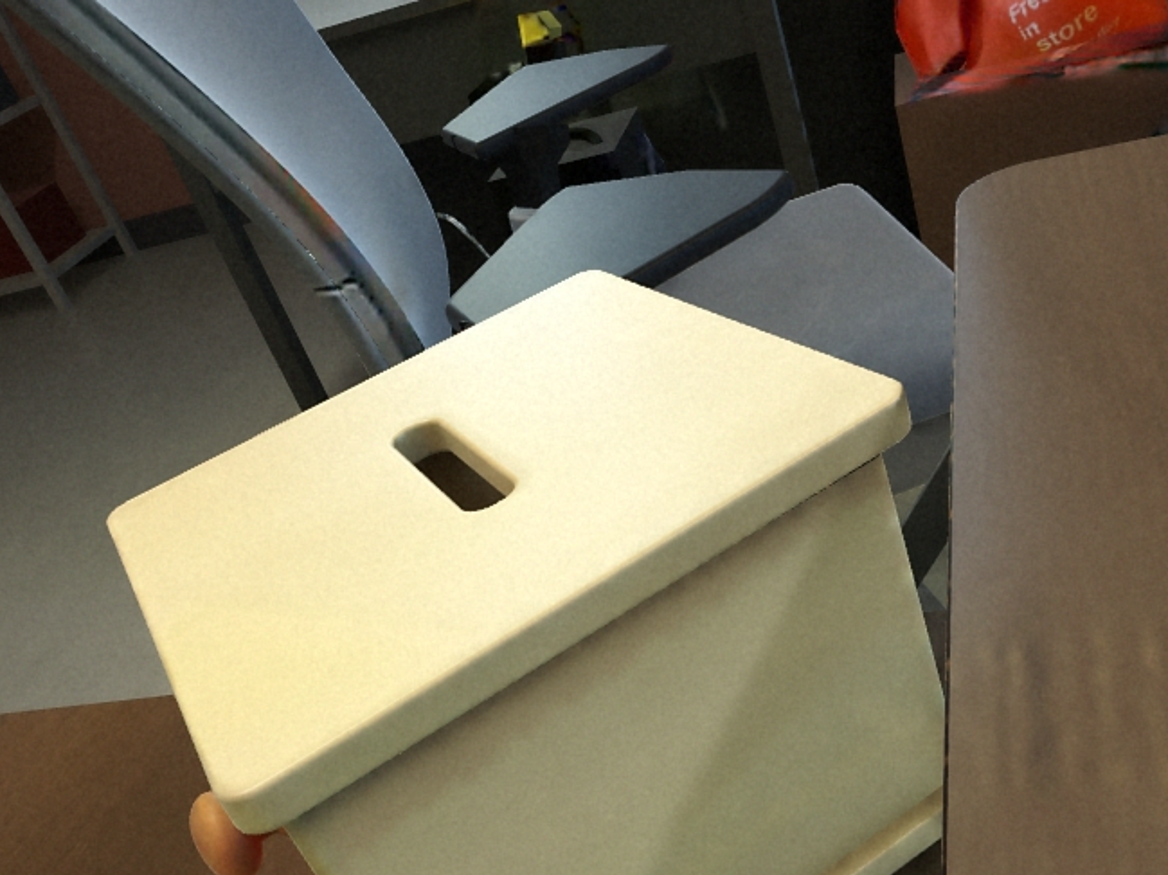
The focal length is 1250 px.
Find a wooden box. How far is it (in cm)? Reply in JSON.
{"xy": [531, 679], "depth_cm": 23.1}
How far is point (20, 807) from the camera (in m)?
0.418
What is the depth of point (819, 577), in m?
0.259
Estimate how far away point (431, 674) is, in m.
0.215
